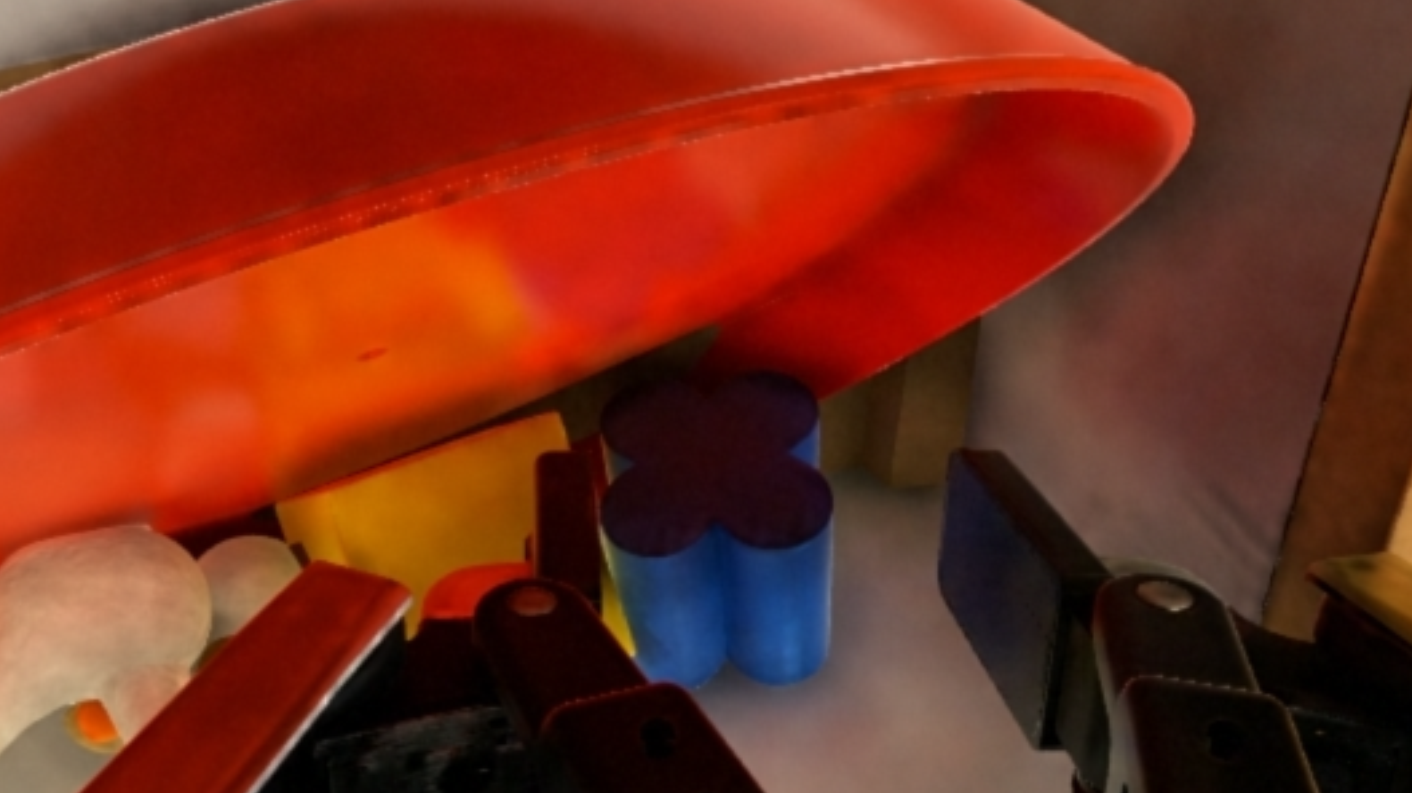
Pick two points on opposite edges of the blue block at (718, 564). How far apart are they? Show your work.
Actual size ≈ 4.8 cm
Endpoints: (710, 394), (724, 661)
Size in pixels = √((724 - 710)² + (661 - 394)²) = 267 px
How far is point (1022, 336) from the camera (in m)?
0.201
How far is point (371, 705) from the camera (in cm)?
11.2
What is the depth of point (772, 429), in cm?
20.1
